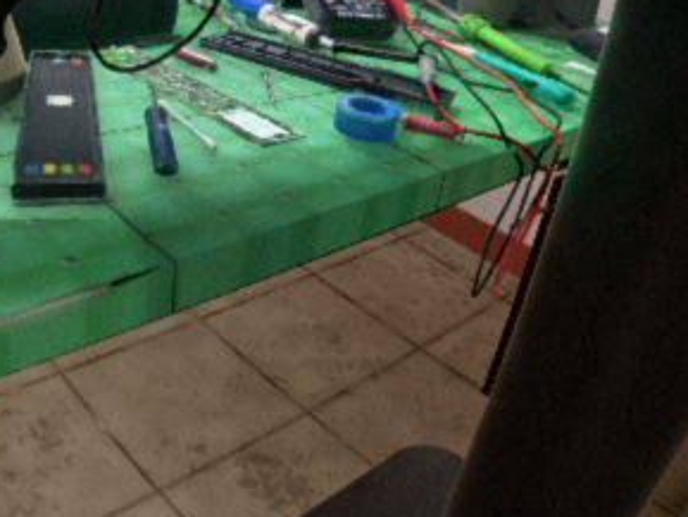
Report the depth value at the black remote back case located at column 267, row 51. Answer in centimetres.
55.3cm.
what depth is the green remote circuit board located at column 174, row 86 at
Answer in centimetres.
46.1cm.
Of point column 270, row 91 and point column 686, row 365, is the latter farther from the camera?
No.
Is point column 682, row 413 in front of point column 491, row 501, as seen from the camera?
Yes.
